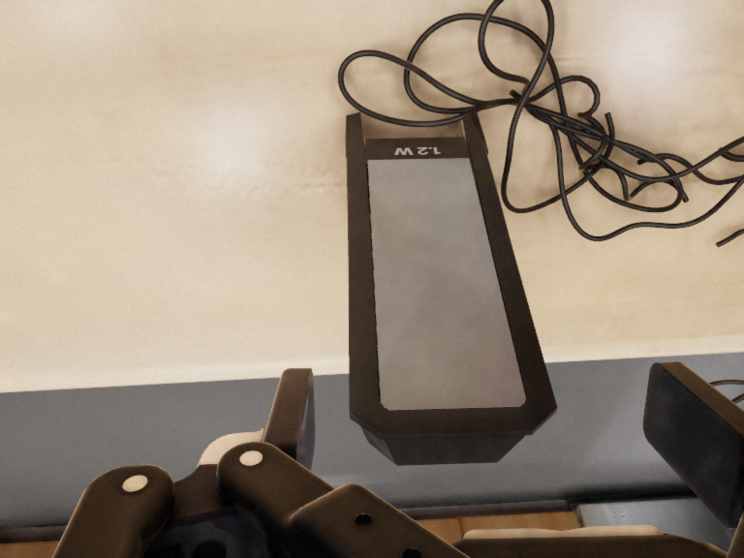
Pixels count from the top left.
I need to know whether the spot at pixel (293, 236) is less than 9 centimetres from the hand's fingertips.
Options: Yes | No
No
Before grasping the cable @ (573, 139), should you move the gripper right?
Options: Yes | No
Yes
what's the forward distance to the cable @ (573, 139) from the fingertips along the approach axis
Options: 61.6 centimetres | 39.0 centimetres | 24.7 centimetres | 15.6 centimetres
15.6 centimetres
How far does the spot at pixel (605, 58) sit to either side of the jaws?
Options: left by 8.7 centimetres | right by 8.7 centimetres
right by 8.7 centimetres
In this image, how far are the gripper's fingertips from the spot at pixel (232, 341)?
Options: 13.8 centimetres | 25.8 centimetres | 3.9 centimetres | 7.3 centimetres
25.8 centimetres
